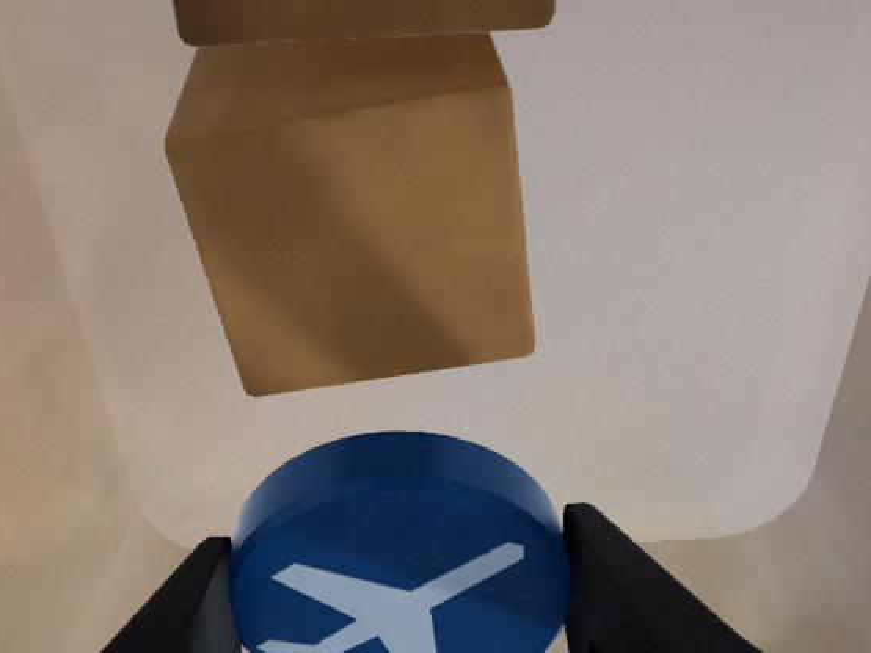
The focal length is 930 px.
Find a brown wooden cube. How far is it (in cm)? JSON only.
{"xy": [289, 190], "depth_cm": 8.1}
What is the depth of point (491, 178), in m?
0.081
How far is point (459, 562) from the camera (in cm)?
10.3
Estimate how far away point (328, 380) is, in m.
0.094
